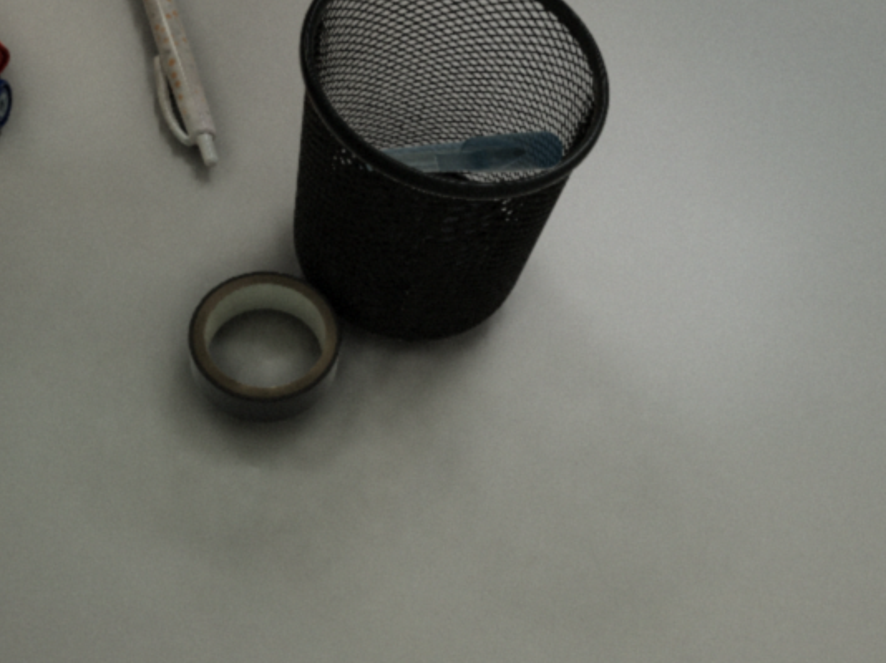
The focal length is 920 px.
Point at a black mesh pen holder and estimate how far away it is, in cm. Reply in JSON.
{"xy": [447, 280], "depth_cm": 28.9}
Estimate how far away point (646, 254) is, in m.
0.38
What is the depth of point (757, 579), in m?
0.32
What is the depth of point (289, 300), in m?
0.32
